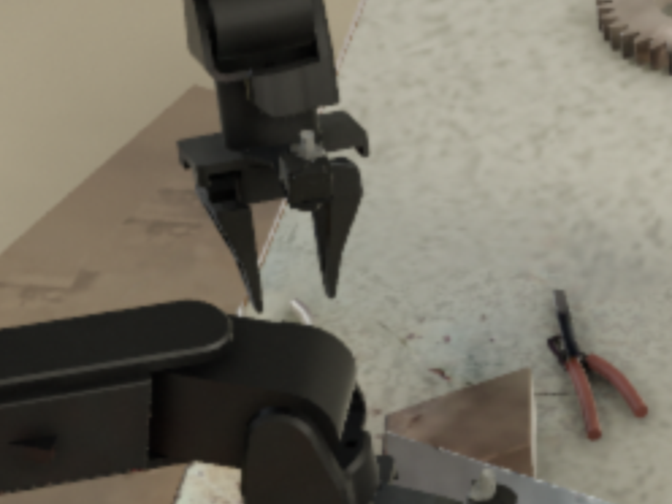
[request] Give the depth of point (12, 104) relative to the camera. Round it.
[reply] 15 feet
[request] What distance is point (12, 212) from the camera at? Round it.
[reply] 14 feet
[request] Is it the case that point (31, 153) lies farther from the camera than point (624, 17)? Return a boolean.
[reply] True
[request] Point (58, 421) or point (47, 172), which one's closer?
[reply] Point (58, 421)
